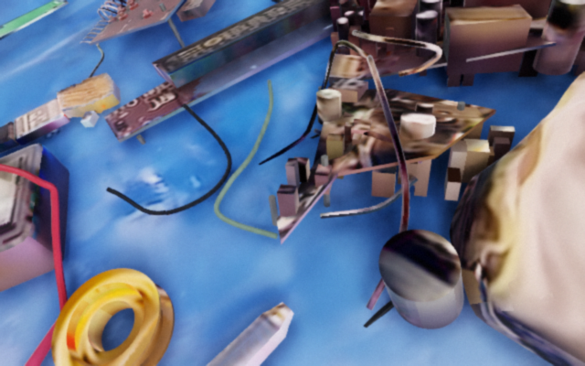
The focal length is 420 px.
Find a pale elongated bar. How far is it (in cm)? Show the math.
Position in the image: (263, 342)
Endpoints: (243, 331), (266, 357)
Size in pixels = √((266 − 243)² + (357 − 331)²) = 35 px
Actual size ≈ 1.2 cm
Distance from the camera = focal length × actual size ÷ size in pixels = 420 × 1.2 ÷ 35 = 14.4 cm
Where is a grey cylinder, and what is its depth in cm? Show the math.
Position in the image: (412, 254)
Endpoints: (407, 230), (440, 328)
Size in pixels = √((440 − 407)² + (328 − 230)²) = 103 px
Actual size ≈ 3.5 cm
Distance from the camera = focal length × actual size ÷ size in pixels = 420 × 3.5 ÷ 103 = 14.3 cm
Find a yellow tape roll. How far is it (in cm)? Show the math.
Position in the image: (143, 297)
Endpoints: (58, 317), (174, 317)
Size in pixels = 174 − 58 = 116 px
Actual size ≈ 4.5 cm
Distance from the camera = focal length × actual size ÷ size in pixels = 420 × 4.5 ÷ 116 = 16.3 cm
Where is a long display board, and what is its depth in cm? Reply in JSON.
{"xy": [281, 37], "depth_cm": 24.9}
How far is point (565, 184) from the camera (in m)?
0.125
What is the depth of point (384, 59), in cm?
21.1
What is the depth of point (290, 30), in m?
0.242
